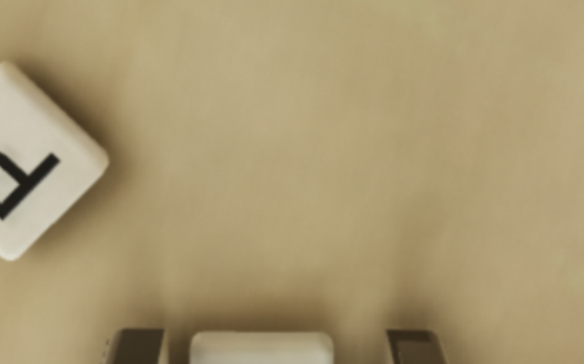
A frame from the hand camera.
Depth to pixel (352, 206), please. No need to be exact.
Close to 15 centimetres.
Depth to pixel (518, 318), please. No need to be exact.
Close to 16 centimetres.
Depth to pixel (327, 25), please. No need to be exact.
Close to 15 centimetres.
